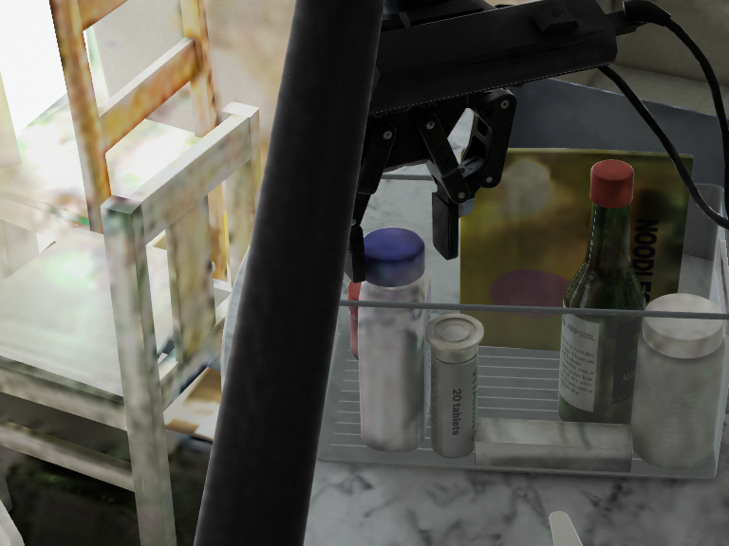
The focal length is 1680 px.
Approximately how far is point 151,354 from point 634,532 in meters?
0.918

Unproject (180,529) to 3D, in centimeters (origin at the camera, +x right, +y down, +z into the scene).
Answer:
(-22.7, 31.7, 207.1)

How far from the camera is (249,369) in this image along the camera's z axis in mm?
351

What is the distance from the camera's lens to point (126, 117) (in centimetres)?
212.9

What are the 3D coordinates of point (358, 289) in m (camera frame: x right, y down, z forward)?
(-0.004, 0.011, 1.097)

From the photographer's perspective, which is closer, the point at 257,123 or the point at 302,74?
the point at 302,74

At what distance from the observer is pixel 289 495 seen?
1.106ft

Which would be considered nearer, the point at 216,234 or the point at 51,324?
the point at 51,324

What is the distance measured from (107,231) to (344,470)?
29.52 inches

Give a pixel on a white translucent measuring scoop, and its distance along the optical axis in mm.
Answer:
[570, 537], 933 mm

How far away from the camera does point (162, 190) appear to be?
68.83 inches

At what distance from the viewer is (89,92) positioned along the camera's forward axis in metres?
2.038

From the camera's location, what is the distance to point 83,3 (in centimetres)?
199.3

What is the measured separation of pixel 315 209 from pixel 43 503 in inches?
71.41

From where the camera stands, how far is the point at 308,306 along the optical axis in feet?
1.179

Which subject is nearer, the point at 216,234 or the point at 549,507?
the point at 549,507

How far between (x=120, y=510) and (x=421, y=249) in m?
1.213

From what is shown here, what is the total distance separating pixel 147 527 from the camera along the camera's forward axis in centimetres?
194.7
